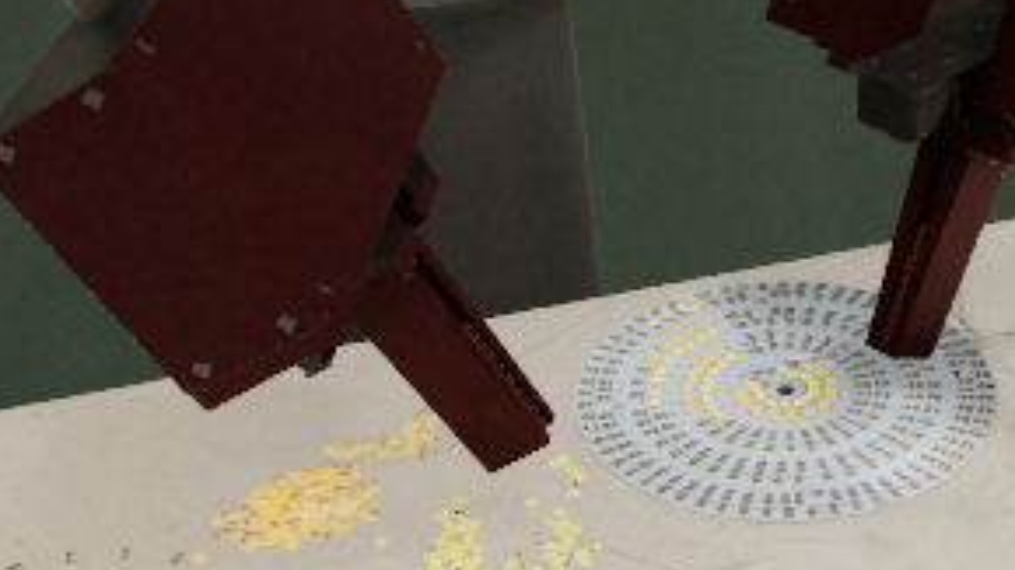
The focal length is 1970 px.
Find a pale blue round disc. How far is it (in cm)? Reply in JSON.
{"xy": [827, 438], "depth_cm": 62.9}
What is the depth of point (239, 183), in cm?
46.6
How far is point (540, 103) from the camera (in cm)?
103.2
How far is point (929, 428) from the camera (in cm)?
63.4
